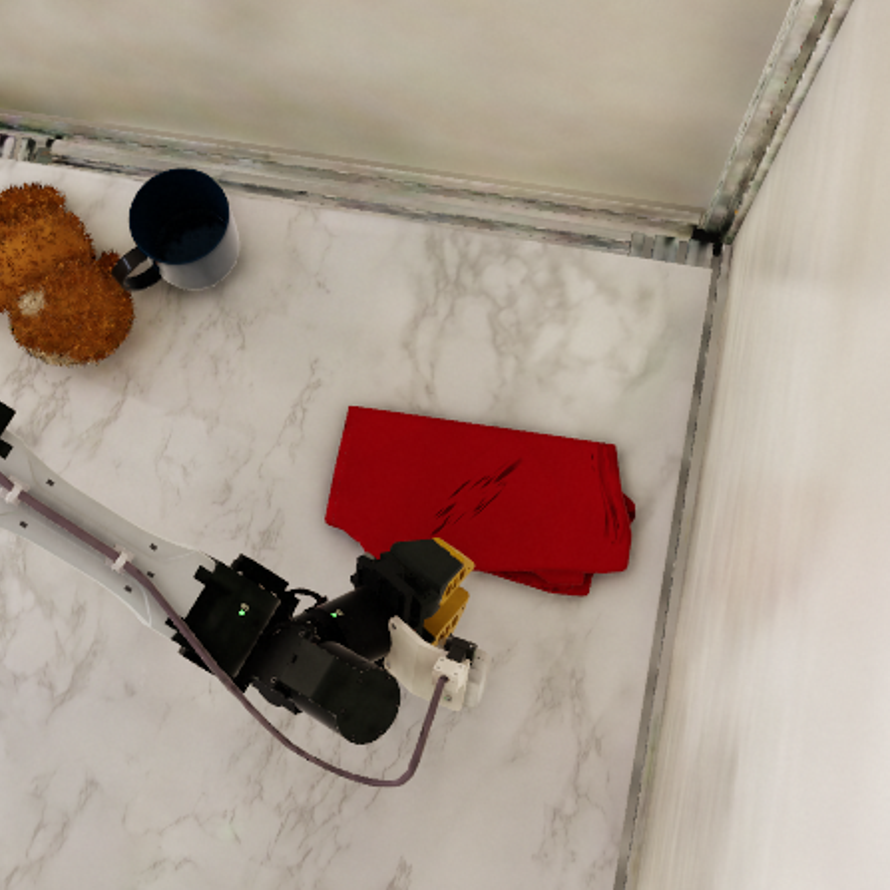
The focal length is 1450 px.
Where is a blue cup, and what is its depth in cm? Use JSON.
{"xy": [166, 235], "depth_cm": 134.6}
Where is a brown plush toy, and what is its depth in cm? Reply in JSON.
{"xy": [66, 315], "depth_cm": 125.3}
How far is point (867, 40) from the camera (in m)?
0.818
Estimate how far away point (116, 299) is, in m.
1.271
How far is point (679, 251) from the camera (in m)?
1.301
